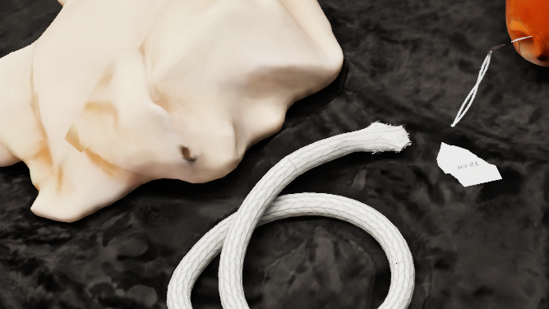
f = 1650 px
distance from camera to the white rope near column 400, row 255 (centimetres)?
Approx. 91.4 cm
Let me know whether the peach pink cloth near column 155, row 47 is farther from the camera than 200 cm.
No
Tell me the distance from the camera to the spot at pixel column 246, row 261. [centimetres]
Approx. 94.0 cm
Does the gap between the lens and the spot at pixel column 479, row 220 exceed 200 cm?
No
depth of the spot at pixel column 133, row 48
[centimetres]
Approx. 97.3 cm
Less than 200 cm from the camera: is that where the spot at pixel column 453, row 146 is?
Yes
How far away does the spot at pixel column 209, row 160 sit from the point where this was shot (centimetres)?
Approx. 94.5 cm
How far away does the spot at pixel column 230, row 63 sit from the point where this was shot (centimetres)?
Approx. 96.3 cm
